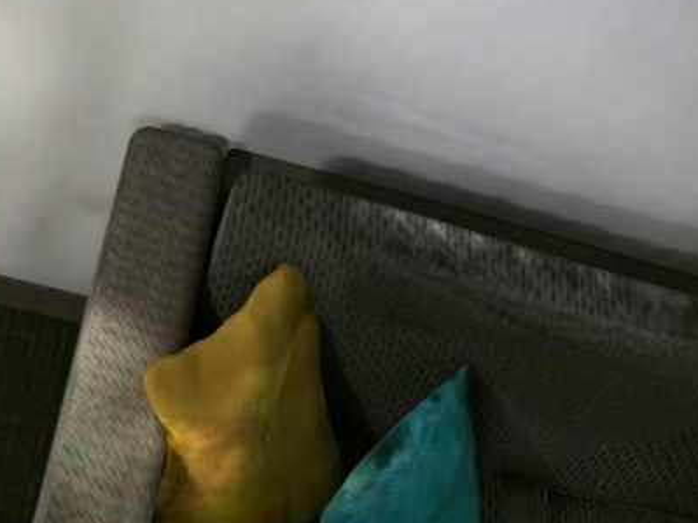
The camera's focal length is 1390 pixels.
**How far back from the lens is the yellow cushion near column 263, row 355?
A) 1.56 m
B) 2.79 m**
A) 1.56 m

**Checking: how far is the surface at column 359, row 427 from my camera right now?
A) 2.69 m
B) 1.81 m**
B) 1.81 m

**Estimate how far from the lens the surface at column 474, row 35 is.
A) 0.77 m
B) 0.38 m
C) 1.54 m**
C) 1.54 m

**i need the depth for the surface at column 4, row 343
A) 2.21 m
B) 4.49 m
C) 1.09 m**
A) 2.21 m

